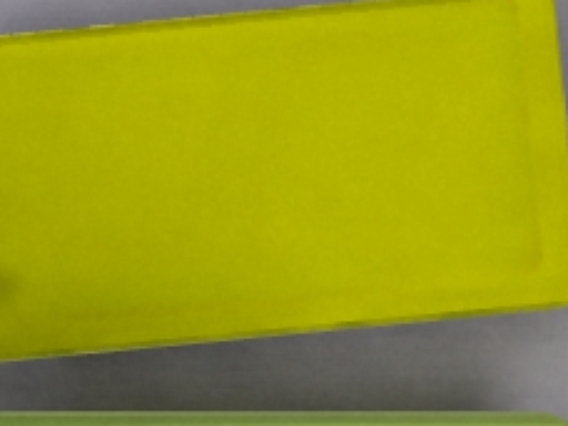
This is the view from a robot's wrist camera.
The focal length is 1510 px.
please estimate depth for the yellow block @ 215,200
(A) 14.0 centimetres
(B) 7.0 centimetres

A

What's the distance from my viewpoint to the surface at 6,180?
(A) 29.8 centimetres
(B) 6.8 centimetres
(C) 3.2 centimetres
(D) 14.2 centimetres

D

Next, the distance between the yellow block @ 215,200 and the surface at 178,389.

2.2 centimetres

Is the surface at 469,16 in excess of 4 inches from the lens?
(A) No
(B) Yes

B

